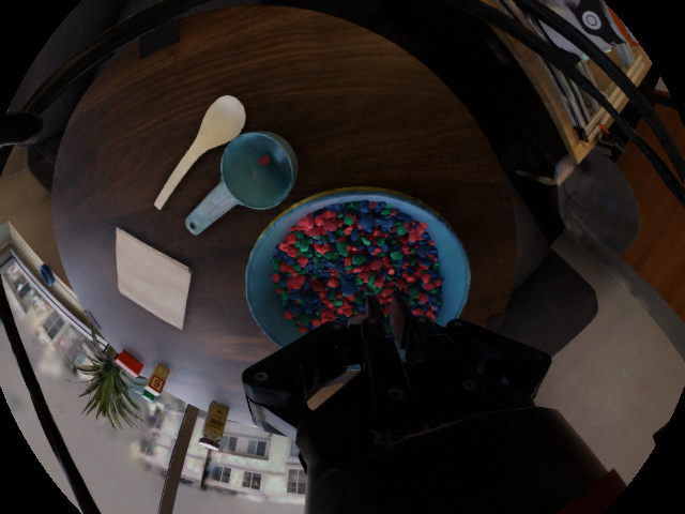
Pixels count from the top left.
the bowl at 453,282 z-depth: 0.192 m
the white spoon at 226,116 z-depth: 0.173 m
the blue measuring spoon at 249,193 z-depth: 0.197 m
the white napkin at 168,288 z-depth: 0.270 m
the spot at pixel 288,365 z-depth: 0.086 m
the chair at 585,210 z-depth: 0.698 m
